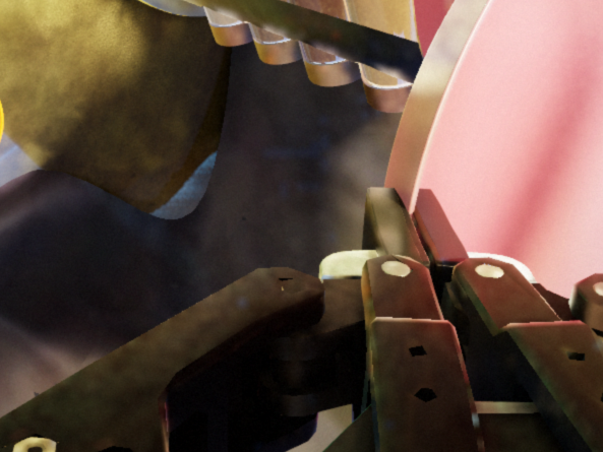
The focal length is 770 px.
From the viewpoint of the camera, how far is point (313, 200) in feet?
2.137

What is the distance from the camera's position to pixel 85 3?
0.547m

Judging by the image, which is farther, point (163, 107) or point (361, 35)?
point (163, 107)

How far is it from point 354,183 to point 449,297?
52.6cm

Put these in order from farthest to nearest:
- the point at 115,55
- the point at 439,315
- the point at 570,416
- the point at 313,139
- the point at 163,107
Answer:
the point at 313,139
the point at 163,107
the point at 115,55
the point at 439,315
the point at 570,416

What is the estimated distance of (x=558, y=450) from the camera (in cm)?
9.3

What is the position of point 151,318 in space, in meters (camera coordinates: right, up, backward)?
(-0.117, -0.072, -0.601)

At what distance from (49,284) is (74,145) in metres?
0.107

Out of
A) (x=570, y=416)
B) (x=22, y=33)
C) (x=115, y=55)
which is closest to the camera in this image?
(x=570, y=416)

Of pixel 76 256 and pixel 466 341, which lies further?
pixel 76 256

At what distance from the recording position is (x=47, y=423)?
3.50 inches

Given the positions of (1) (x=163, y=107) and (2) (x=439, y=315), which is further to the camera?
(1) (x=163, y=107)

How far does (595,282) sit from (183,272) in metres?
0.518

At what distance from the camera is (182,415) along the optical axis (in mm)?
100

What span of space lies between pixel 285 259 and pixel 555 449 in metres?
0.539

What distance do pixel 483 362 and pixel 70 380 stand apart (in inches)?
2.33

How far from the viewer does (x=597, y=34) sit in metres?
0.202

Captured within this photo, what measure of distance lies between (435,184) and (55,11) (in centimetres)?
42.9

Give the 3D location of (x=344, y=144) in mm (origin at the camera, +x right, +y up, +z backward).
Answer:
(37, 70, -660)

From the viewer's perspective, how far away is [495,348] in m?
0.110

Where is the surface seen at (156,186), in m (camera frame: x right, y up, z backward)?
(-0.121, 0.033, -0.642)

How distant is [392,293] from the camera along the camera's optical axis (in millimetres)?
119

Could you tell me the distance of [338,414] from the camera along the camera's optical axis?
20.99 inches
